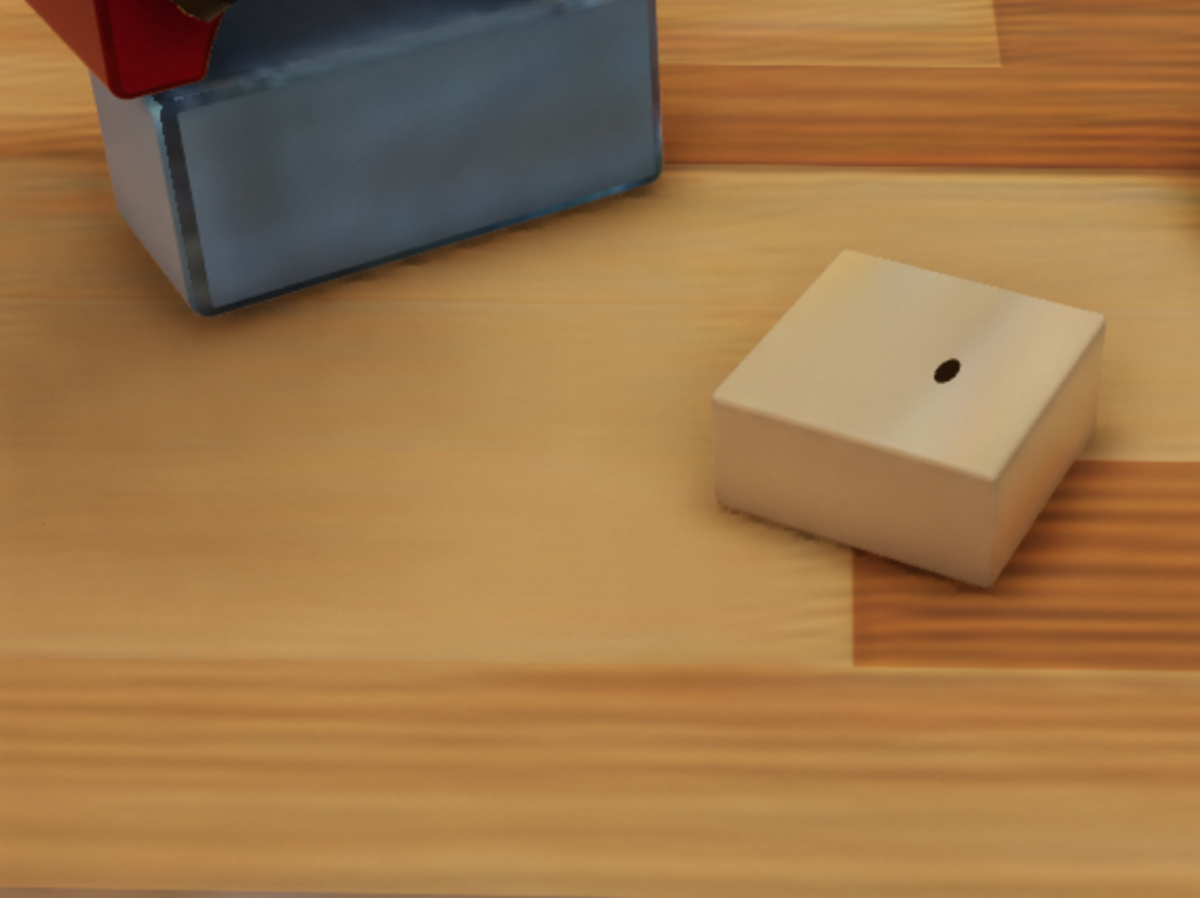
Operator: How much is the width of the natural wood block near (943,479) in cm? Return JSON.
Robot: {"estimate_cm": 3.4}
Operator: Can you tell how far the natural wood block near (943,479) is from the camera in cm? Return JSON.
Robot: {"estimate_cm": 20.0}
